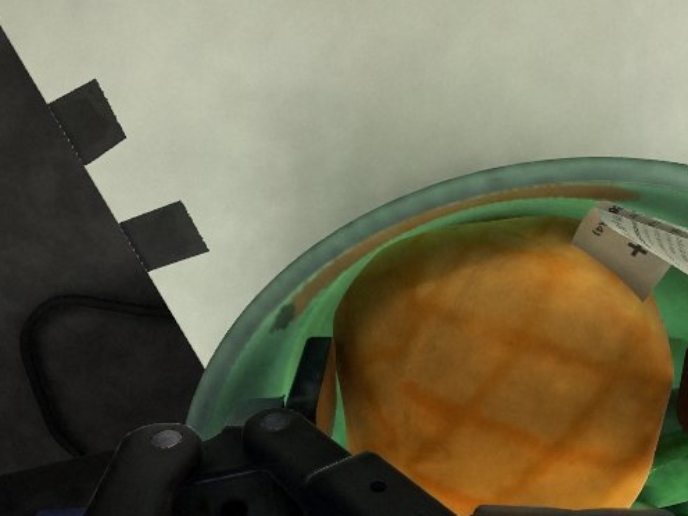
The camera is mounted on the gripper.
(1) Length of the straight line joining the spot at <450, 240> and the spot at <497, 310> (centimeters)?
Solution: 2.2 centimeters
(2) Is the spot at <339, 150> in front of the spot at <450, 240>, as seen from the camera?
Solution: no
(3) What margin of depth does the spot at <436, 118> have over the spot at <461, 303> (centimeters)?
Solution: 6.3 centimeters
